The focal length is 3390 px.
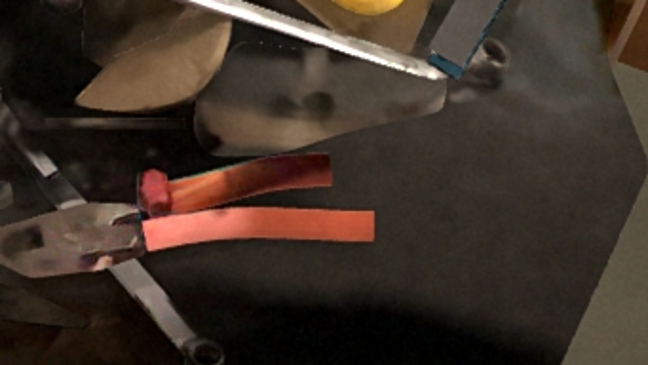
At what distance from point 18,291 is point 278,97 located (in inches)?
6.59

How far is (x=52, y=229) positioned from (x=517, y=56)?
26.6 cm

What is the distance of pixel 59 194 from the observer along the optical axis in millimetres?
1601

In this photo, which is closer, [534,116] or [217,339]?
[217,339]

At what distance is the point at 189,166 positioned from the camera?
5.339ft

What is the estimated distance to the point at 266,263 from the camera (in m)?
1.592

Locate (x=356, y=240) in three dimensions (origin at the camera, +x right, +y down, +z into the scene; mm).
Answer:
(15, 27, 1599)

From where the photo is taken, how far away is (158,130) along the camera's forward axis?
164.1 cm

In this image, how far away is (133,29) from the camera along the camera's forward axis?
1634 mm

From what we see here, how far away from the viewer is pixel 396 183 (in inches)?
64.22

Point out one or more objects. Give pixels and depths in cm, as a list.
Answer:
- ring wrench (31, 160): 161.4 cm

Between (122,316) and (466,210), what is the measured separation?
0.178 metres

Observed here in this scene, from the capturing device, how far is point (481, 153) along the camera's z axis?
64.90 inches

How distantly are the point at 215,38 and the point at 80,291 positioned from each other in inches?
5.46

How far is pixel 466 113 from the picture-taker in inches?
65.54

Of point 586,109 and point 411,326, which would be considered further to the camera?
point 586,109

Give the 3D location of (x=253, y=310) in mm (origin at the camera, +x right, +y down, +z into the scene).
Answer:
(-33, 59, 1573)
